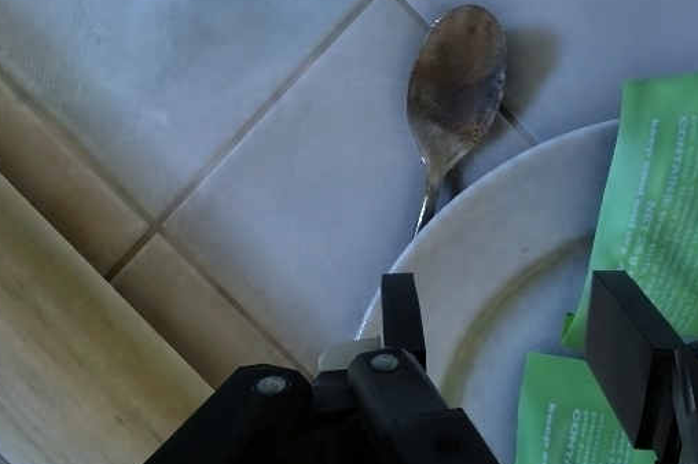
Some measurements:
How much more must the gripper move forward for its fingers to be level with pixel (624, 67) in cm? Something like 10.5 cm.
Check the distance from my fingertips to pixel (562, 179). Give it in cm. I estimate 8.1 cm.
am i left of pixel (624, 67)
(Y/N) Y.
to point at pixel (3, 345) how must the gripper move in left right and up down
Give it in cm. About 13.1 cm to the left and 2.7 cm down.
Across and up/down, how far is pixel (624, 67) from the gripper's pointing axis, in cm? To center pixel (624, 67) on the tool axis, the gripper moves 5.4 cm to the right and 3.6 cm up.
